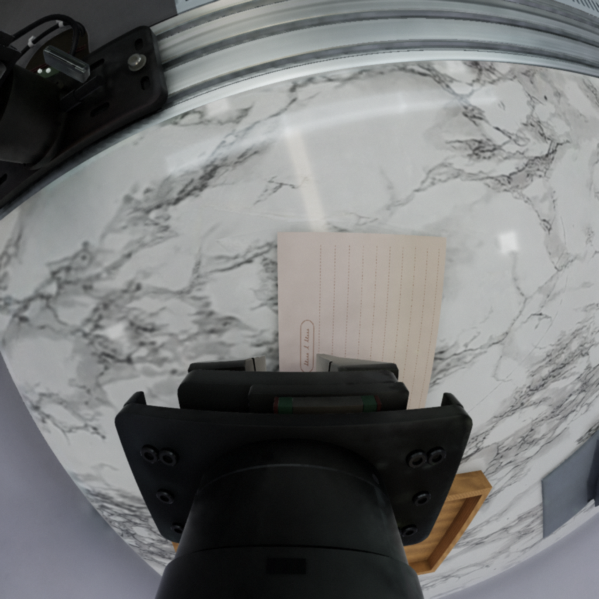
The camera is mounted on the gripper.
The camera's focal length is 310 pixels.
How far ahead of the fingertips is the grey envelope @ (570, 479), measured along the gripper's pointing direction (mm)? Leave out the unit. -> 17
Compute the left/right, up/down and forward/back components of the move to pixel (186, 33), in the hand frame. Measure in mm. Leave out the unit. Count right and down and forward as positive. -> [-75, -223, 24]
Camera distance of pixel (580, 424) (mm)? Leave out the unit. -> 224
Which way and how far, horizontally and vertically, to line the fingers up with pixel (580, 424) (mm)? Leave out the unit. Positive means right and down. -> [316, 110]
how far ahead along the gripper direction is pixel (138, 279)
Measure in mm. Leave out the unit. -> 19
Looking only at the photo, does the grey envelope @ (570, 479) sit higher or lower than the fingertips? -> lower
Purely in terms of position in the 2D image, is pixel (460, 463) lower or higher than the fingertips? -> lower
